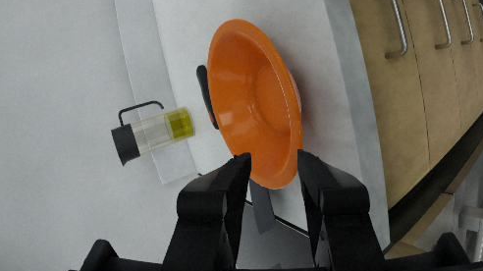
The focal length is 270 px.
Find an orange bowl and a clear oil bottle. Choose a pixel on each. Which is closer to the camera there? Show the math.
Orange bowl: pixel (253, 104), depth ≈ 31.6 cm
Clear oil bottle: pixel (174, 123), depth ≈ 55.0 cm
Depths: 31.6 < 55.0
Closer to the camera: orange bowl
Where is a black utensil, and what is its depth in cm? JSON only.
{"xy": [266, 225], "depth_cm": 33.1}
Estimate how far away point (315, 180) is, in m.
0.108
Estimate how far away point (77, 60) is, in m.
0.529
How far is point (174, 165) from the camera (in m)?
0.682
